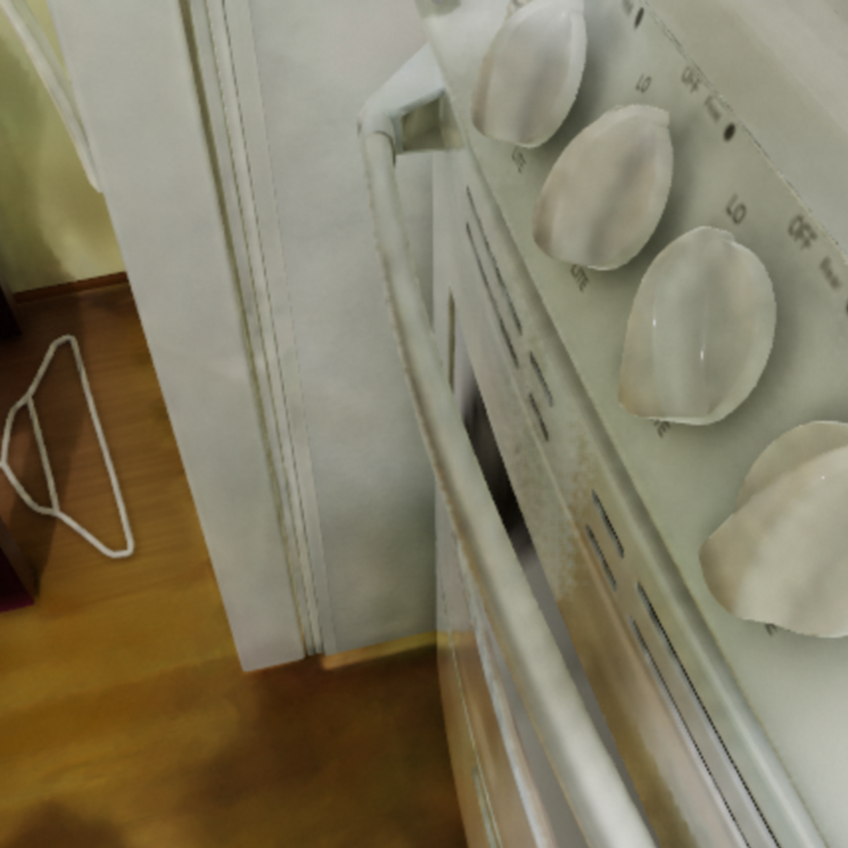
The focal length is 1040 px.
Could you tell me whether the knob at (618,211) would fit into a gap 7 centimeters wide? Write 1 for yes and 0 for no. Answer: 1
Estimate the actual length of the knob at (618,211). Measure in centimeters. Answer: around 5.2 centimeters
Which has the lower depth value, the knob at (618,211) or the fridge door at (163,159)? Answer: the knob
